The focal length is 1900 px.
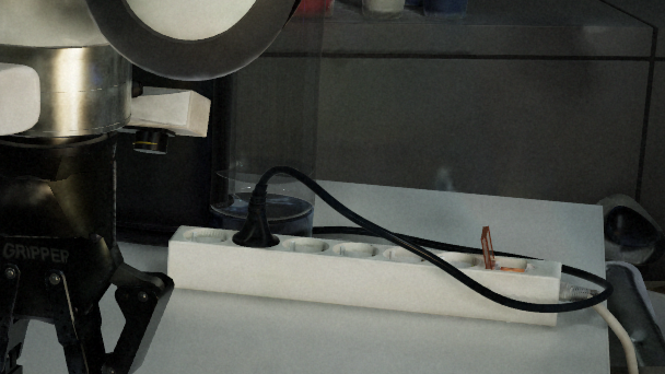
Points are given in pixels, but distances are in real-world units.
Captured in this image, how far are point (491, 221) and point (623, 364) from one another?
0.50 meters

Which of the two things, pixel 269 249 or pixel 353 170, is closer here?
pixel 269 249

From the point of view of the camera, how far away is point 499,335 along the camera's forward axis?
1510 millimetres

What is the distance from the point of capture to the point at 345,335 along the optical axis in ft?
4.89

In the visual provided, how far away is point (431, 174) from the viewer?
2538 millimetres

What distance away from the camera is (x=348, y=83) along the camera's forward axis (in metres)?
2.48

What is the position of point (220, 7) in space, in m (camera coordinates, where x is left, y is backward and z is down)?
(0.050, -0.842, -0.080)

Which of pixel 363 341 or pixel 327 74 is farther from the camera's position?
pixel 327 74

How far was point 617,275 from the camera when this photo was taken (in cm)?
232.0

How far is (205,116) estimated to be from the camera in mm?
1068

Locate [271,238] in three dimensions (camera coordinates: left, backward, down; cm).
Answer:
(5.0, -156.3, 4.3)

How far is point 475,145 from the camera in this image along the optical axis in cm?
254.1

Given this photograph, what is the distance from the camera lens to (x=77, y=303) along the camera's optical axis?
1003mm

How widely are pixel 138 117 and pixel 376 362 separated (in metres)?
0.46

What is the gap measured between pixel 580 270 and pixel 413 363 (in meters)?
0.25

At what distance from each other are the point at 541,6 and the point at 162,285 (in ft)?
5.69

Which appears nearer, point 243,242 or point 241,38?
point 241,38
